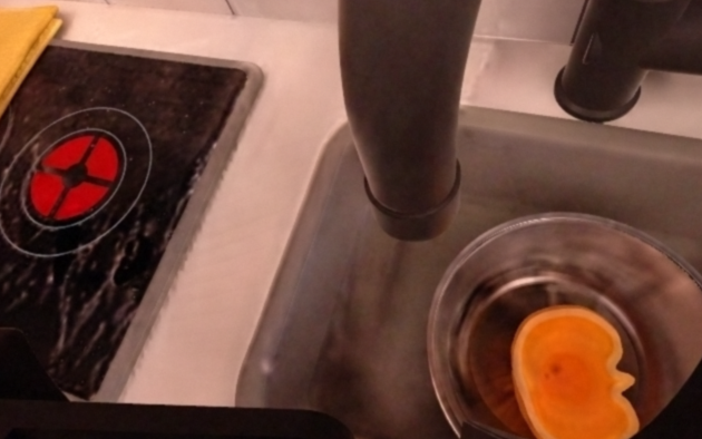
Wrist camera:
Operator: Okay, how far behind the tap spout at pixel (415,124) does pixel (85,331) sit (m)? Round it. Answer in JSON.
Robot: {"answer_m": 0.13}
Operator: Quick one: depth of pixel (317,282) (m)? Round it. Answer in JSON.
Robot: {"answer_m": 0.22}
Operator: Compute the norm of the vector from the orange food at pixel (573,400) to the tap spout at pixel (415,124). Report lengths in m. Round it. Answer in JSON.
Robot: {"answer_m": 0.17}
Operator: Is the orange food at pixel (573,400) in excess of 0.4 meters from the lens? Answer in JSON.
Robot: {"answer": false}
